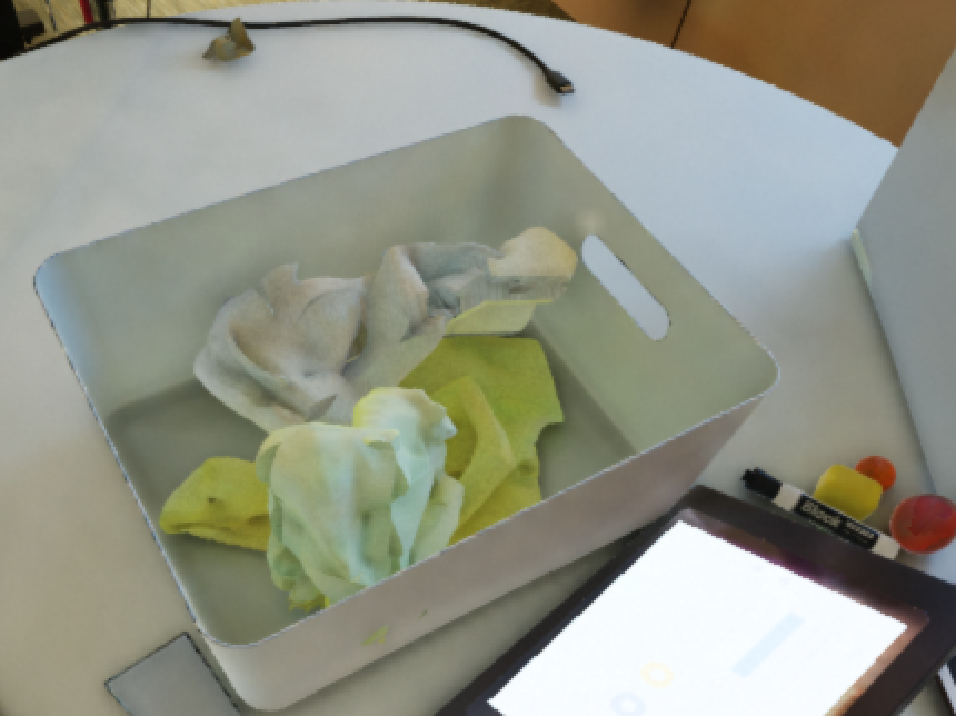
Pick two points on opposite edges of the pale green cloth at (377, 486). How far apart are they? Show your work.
Physical size ~ 12.1 cm
Edge pixels: (271, 532), (444, 458)
Size in the image = sqrt((444 - 271)**2 + (532 - 458)**2) = 188 px
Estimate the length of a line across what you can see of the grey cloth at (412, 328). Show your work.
Physical size ~ 26.9 cm
Edge pixels: (193, 366), (535, 308)
Size in the image = sqrt((535 - 193)**2 + (366 - 308)**2) = 347 px
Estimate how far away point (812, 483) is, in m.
0.701
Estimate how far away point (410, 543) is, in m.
0.528
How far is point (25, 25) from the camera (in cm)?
199.3
